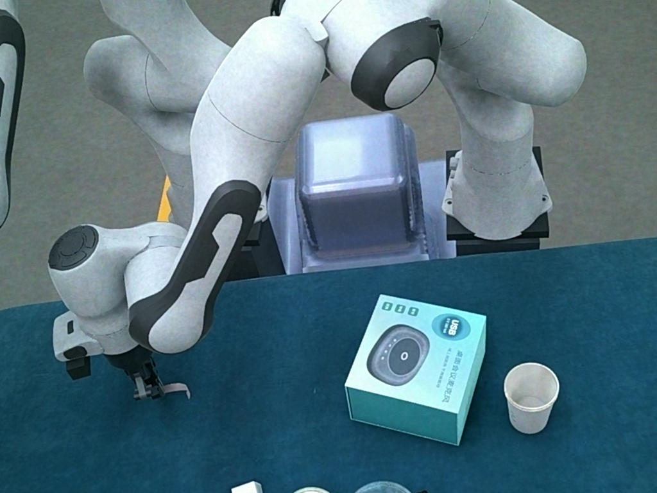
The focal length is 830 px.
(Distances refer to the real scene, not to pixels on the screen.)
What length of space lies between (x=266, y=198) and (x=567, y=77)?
0.624 m

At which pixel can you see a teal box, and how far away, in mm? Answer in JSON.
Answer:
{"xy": [420, 346], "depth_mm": 1176}

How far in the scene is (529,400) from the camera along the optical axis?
1.192 meters

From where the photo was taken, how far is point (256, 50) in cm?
85.8

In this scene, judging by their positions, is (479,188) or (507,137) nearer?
(507,137)

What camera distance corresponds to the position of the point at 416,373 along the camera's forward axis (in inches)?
45.25

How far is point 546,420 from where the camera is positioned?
45.79 inches

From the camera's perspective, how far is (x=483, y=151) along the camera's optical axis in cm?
126.3

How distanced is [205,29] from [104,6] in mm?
146

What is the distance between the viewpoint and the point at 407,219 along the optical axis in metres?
1.562

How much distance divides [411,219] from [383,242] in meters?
0.073

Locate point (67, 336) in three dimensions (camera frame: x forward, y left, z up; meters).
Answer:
(1.106, 0.350, -0.121)

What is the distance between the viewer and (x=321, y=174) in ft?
4.990

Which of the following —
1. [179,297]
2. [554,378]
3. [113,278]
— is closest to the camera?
[179,297]

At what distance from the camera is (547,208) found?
4.606 feet

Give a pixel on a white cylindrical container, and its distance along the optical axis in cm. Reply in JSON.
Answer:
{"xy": [536, 395], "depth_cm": 118.8}

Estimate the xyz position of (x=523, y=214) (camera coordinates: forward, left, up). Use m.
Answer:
(1.371, -0.324, 0.053)

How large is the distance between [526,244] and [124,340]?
68.7cm

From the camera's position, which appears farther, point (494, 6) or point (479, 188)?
point (479, 188)
